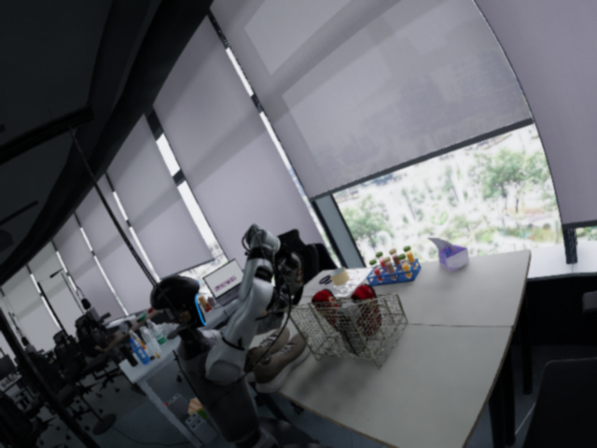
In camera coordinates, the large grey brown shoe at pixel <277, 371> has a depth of 867 mm.
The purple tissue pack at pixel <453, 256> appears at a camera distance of 996 mm.
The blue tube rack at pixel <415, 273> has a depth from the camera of 1148 mm.
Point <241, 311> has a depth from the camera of 588 mm.
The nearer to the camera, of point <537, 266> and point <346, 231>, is point <537, 266>.
